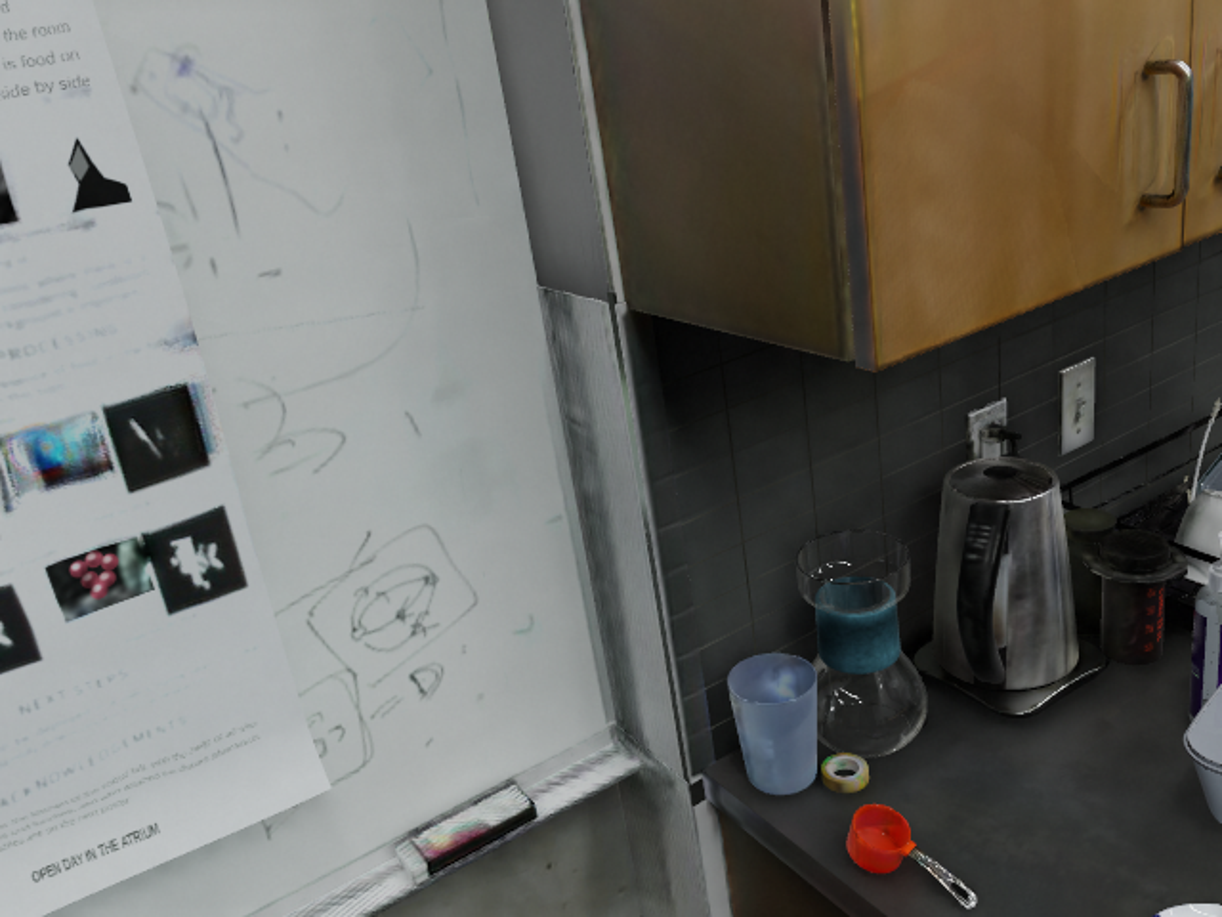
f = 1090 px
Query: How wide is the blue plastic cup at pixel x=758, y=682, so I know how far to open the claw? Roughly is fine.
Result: 8 cm.
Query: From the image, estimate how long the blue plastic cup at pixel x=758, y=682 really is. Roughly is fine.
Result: 14 cm.
